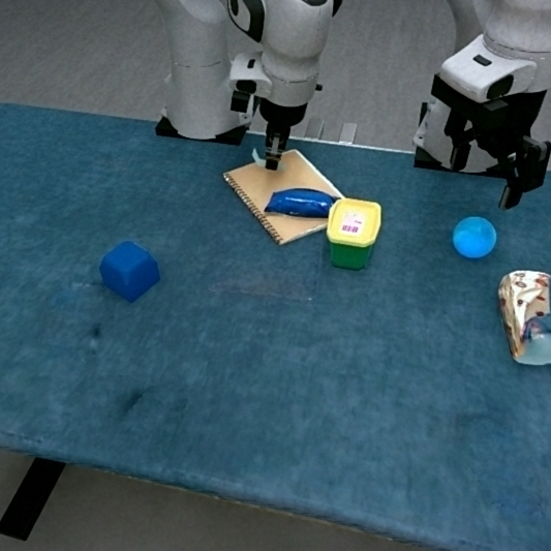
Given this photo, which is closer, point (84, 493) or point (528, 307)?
point (528, 307)

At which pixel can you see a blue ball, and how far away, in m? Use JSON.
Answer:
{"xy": [468, 235], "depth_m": 0.911}

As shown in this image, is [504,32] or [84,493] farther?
[84,493]

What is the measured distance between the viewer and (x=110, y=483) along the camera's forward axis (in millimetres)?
1469

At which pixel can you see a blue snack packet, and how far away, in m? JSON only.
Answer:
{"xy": [286, 203], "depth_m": 0.994}

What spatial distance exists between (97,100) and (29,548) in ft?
6.421

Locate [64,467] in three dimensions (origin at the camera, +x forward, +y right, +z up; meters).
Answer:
(1.496, -0.525, -0.478)

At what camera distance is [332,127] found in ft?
8.323

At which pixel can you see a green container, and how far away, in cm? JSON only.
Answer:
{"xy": [344, 259], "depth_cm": 91.7}

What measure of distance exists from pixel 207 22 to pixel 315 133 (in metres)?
0.335

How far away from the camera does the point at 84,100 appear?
270.2cm

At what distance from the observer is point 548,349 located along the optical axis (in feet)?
2.550

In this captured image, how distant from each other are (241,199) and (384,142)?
1553mm

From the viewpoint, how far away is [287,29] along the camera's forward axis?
803 millimetres

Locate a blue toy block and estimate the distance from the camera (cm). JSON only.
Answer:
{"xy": [139, 274], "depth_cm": 87.0}

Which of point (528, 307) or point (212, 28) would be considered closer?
point (528, 307)

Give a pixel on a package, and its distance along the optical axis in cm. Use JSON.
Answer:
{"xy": [537, 331], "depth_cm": 77.8}

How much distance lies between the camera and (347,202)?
0.934 meters

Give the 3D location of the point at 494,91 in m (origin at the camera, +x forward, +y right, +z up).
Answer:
(0.639, 0.228, 0.192)

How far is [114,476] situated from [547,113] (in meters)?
2.243

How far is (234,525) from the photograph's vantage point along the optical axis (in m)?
1.401

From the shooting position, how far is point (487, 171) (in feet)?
3.561
